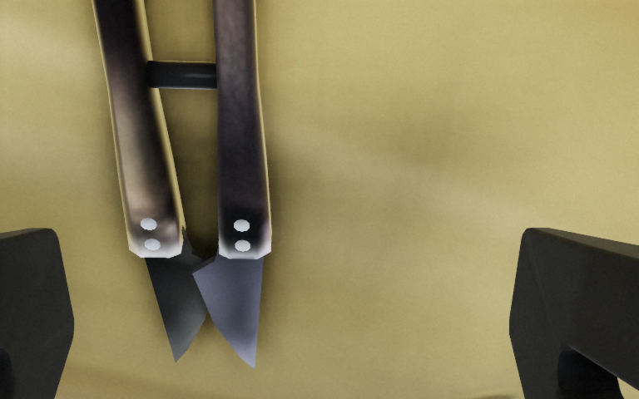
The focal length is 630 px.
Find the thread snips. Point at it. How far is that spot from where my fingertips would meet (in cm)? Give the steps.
Where the fingertips would meet: at (291, 279), depth ≈ 7.4 cm
Thread snips: at (232, 76), depth ≈ 8.4 cm
Forward = object depth − fingertip depth = 8.4 − 7.4 = 1.0 cm
Right of the fingertips ≈ -0.8 cm
Down from the fingertips ≈ -2.6 cm
Straight-line distance = √(forward² + right² + down²) = √(1.0² + (-0.8)² + (-2.6)²) = 2.9 cm
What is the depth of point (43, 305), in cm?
6.7
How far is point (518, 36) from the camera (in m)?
0.091
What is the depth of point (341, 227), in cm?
11.5
